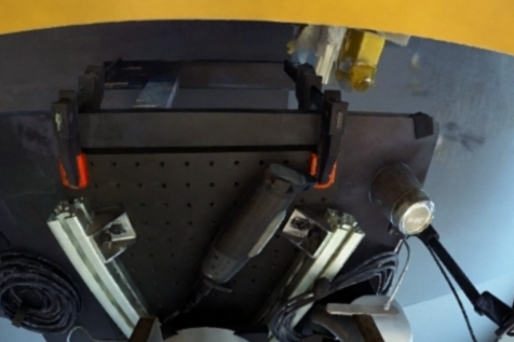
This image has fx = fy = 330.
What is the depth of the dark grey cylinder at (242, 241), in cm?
36.6
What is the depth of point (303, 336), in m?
0.432
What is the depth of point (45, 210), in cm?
35.2
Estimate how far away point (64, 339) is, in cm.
46.4
